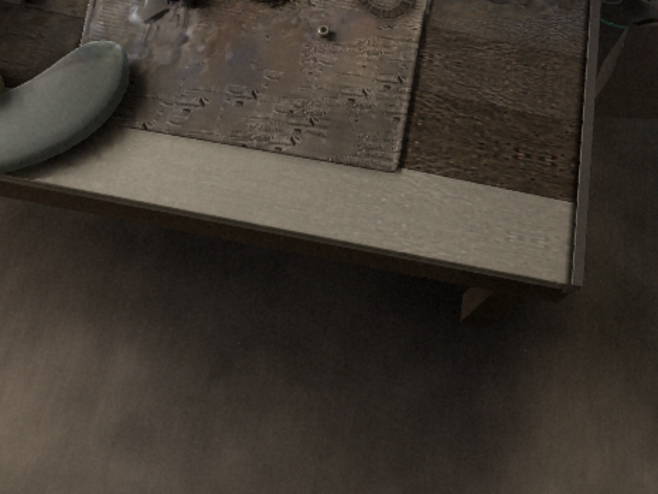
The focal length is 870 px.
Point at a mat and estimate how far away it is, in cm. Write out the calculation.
Pixel: (337, 116)
Edges: (87, 4), (417, 62)
Size in the image = sqrt((417 - 87)^2 + (62 - 4)^2) = 335 px
Actual size: about 54.9 cm
Depth = focal length * actual size / size in the image = 870 * 54.9 / 335 = 142.6 cm
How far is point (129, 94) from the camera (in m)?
1.374
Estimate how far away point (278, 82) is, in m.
1.423
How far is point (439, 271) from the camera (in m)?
1.428
